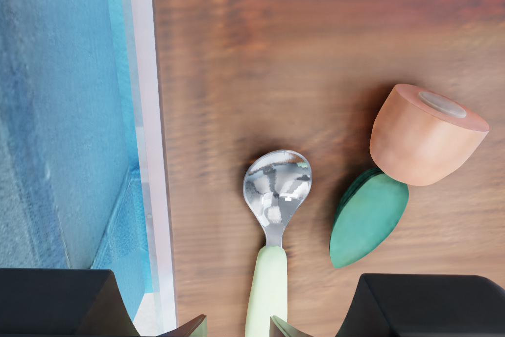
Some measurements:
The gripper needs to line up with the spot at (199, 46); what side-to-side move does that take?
0.017 m left.
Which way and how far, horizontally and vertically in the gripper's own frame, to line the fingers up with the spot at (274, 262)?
0.017 m right / 0.013 m up.
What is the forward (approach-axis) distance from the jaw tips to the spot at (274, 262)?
About 0.023 m.
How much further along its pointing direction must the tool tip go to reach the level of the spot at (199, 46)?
About 0.036 m.
